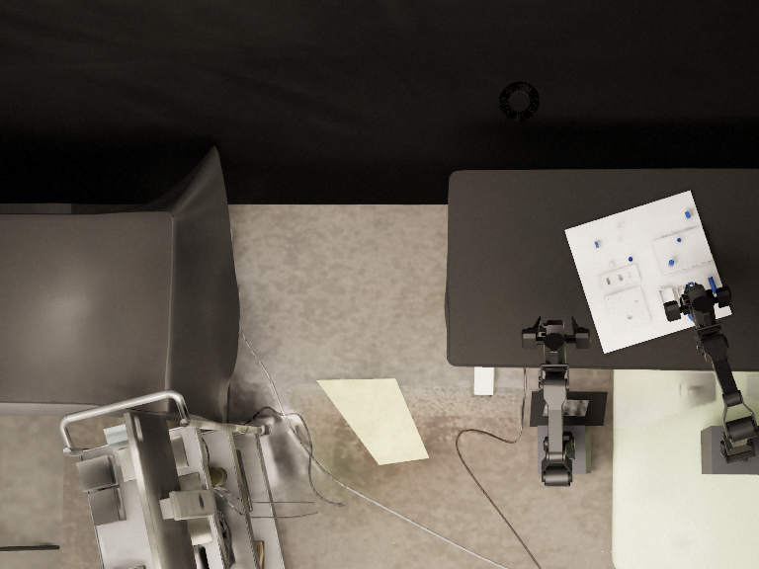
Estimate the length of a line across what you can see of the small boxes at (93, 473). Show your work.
True size ≈ 11.1 cm
Endpoints: (79, 476), (116, 469)
Size in pixels = √((116 - 79)² + (476 - 469)²) = 38 px
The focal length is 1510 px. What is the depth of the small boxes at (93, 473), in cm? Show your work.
Distance = focal length × true size / size in pixels = 1510 × 11.1 / 38 = 441.1 cm
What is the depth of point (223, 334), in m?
5.165
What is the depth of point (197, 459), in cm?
449.5
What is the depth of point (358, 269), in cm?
546.4
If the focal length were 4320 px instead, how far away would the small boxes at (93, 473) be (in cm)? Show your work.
Distance = focal length × true size / size in pixels = 4320 × 11.1 / 38 = 1261.9 cm
